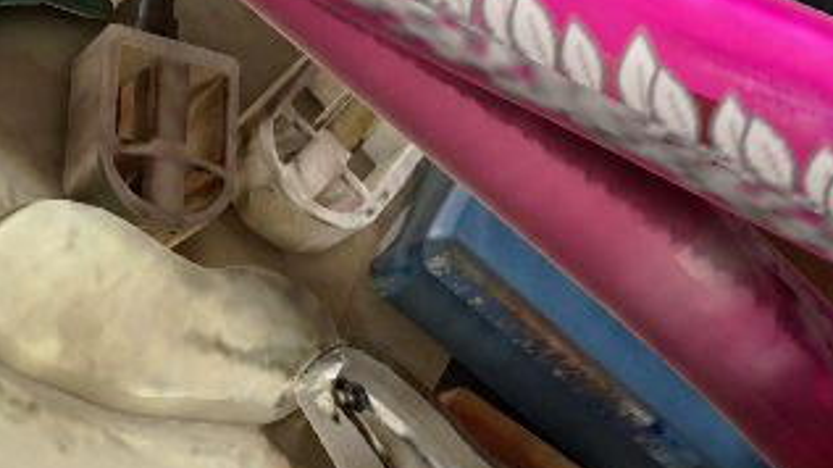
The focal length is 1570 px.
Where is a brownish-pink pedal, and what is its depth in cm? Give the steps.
Location: (169, 122)
Endpoints: (68, 110), (236, 123)
Span in the image = √((236 − 68)² + (123 − 110)²) = 169 px
Physical span ≈ 6.6 cm
Distance from the camera = focal length × physical span ÷ span in the image = 1570 × 6.6 ÷ 169 = 61.3 cm
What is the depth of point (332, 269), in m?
0.67
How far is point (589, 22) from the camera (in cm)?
30.9
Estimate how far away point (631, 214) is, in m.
0.36
